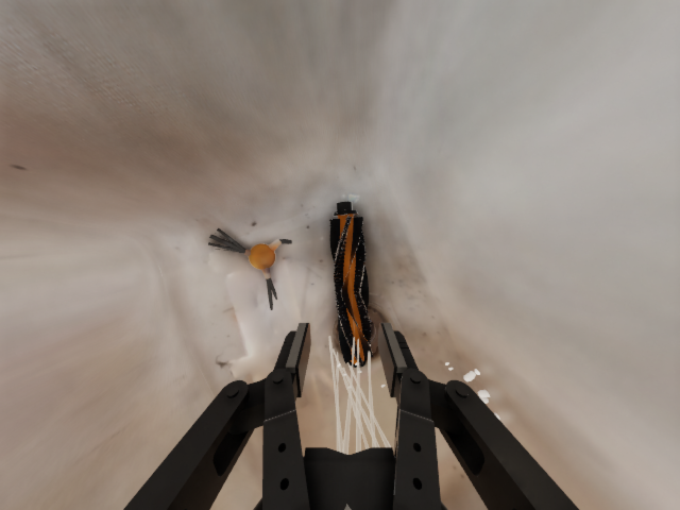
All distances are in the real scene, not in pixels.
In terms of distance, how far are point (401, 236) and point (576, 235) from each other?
0.466 feet

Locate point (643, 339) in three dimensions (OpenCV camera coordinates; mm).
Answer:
(87, 24, 58)

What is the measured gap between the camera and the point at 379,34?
0.288 feet

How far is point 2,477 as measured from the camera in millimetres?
110

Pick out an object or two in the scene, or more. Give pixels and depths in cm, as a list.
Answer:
- side brush [265,259]: 21.7 cm

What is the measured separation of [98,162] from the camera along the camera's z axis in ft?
0.357

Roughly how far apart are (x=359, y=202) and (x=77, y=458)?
11.31 inches

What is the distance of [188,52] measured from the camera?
8.1 centimetres

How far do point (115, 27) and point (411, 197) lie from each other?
0.521 ft

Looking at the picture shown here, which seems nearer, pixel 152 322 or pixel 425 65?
pixel 425 65

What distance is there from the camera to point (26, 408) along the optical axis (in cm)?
12.4

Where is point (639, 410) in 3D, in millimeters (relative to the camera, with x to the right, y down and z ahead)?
(100, 52, 68)

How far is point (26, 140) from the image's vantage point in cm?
8.8

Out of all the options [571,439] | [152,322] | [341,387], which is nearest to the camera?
[571,439]

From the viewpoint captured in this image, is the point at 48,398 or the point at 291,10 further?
the point at 48,398

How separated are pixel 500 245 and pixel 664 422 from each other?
6.9cm

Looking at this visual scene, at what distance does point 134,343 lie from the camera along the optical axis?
0.609 feet

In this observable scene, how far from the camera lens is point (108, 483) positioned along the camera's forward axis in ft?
0.467
